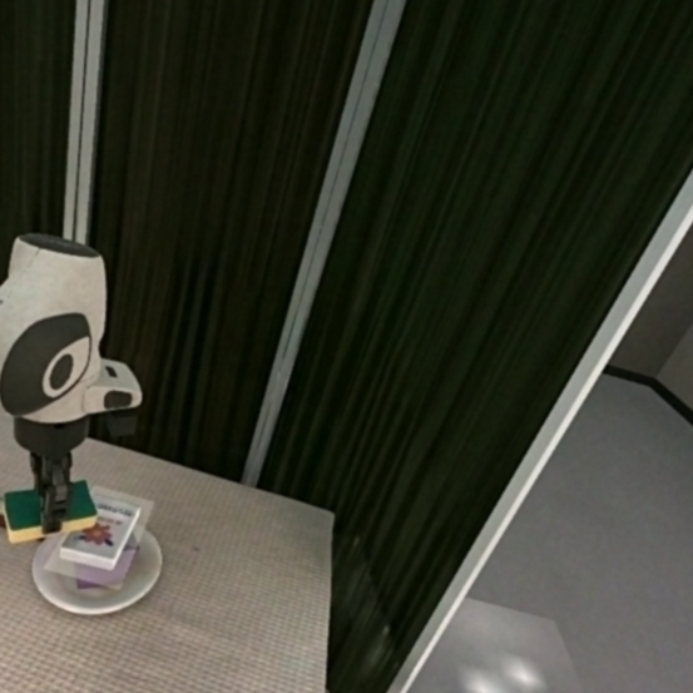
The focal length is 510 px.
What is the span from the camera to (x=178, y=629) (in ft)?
2.167

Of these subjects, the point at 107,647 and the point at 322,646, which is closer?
the point at 107,647

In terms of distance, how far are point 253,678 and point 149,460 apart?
17.33 inches

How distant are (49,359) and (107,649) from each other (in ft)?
1.442

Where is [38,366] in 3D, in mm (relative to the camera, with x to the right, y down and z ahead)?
(-242, 16, 379)

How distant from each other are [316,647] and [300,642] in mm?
24

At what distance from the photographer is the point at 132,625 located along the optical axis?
0.643m

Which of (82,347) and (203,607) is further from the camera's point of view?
(203,607)

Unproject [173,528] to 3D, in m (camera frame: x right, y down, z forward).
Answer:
(-0.288, 0.301, 0.810)

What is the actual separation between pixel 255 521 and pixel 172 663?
28.4 cm

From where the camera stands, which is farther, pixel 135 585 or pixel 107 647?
pixel 135 585

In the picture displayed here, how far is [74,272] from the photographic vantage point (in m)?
0.434

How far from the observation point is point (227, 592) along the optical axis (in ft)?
2.420

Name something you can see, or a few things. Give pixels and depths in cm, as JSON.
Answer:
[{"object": "green sponge", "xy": [26, 521], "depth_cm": 54.9}, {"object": "white packet", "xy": [115, 523], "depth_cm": 67.0}]

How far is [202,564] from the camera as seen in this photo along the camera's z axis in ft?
2.512

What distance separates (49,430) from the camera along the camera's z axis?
498mm

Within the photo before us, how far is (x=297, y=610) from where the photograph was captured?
0.750 metres

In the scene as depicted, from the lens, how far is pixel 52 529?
1.833ft
